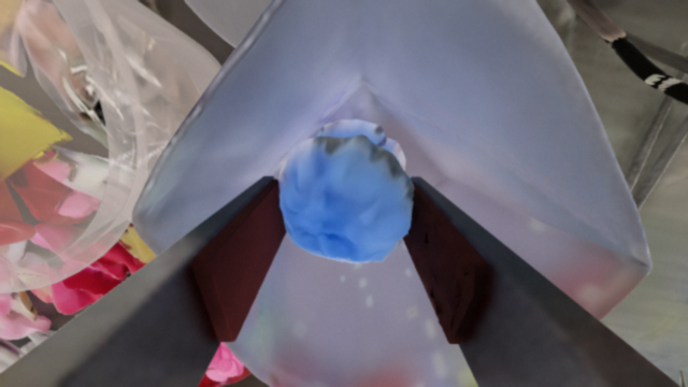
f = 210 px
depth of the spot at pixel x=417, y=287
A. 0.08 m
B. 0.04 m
A
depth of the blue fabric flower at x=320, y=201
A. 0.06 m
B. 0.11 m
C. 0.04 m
A
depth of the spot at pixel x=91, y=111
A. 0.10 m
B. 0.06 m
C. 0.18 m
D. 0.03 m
A
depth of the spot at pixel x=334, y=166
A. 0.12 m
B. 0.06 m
B
